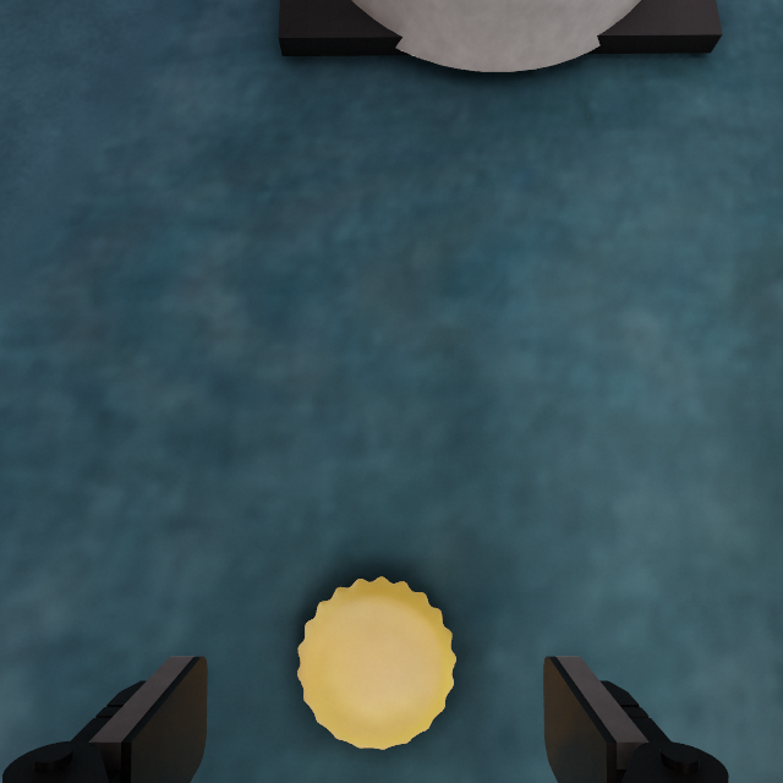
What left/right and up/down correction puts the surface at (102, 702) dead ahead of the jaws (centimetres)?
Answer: left by 8.3, down by 2.4
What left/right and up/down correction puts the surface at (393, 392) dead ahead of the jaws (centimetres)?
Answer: right by 0.4, up by 7.0
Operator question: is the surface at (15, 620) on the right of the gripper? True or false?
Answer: false
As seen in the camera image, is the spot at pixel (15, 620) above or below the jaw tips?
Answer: above
